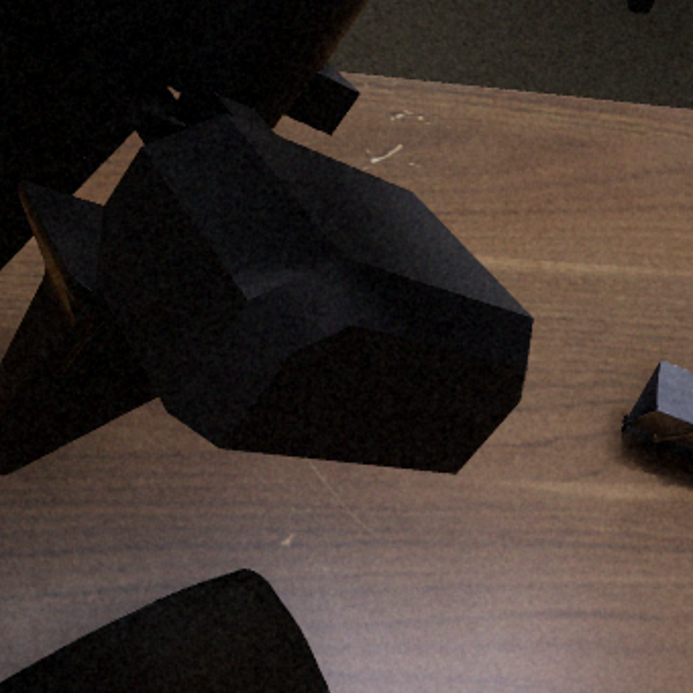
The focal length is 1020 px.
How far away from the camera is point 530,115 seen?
0.508 meters

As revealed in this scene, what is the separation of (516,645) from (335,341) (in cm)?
26.4

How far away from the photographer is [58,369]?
7.11 inches

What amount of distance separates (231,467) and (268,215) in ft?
0.816

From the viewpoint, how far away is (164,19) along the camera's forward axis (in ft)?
0.506

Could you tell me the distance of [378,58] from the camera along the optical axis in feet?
5.979

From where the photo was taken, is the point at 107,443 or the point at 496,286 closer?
the point at 496,286

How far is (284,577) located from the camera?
1.147ft

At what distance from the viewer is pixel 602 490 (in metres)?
0.400

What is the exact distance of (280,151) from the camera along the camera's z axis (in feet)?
0.465

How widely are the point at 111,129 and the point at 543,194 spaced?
287mm

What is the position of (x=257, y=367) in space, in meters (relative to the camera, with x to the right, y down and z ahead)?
(-0.011, 0.002, 0.121)

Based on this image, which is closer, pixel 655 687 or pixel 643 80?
pixel 655 687

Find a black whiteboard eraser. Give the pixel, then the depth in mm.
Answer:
[153,683], 293 mm

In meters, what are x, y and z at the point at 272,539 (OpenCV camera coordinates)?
(-0.026, 0.066, 0.356)

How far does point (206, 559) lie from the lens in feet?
1.135

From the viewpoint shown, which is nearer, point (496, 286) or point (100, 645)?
point (496, 286)
